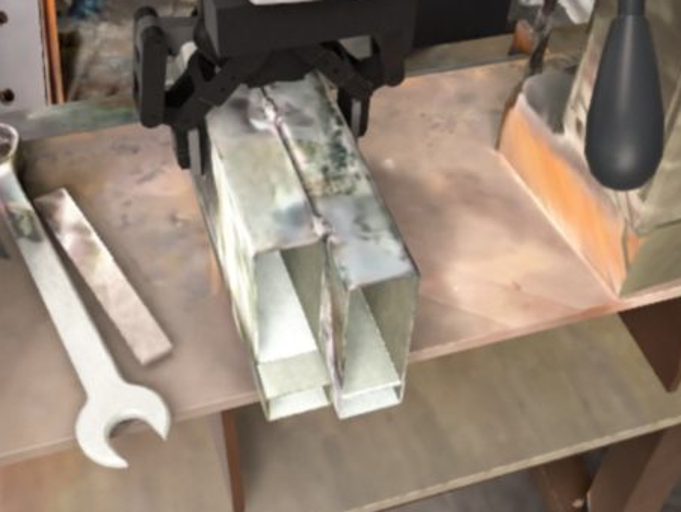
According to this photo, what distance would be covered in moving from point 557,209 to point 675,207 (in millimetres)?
98

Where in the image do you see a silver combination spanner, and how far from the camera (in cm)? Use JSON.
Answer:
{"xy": [100, 405], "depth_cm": 55.5}

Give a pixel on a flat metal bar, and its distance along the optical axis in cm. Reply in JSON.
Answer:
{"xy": [138, 322], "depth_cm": 59.4}

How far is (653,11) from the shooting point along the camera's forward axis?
0.52 metres

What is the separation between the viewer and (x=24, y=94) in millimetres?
1551

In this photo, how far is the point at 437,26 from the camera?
1.34m

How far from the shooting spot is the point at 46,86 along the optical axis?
5.110 ft

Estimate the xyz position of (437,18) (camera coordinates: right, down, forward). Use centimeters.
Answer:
(13.0, -31.9, 133.2)

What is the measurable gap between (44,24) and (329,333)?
1.18 m

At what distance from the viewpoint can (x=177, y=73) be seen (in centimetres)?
62.0

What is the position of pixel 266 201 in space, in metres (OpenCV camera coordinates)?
(-0.038, -0.028, 0.510)

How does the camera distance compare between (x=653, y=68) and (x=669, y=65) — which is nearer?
(x=653, y=68)

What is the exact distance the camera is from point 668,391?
2.560 feet

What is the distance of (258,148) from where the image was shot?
0.54 meters

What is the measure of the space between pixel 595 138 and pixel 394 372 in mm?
216

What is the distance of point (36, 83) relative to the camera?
154.8cm

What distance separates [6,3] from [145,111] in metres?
1.11

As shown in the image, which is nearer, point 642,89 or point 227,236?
point 642,89

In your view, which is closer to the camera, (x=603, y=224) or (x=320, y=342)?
(x=320, y=342)
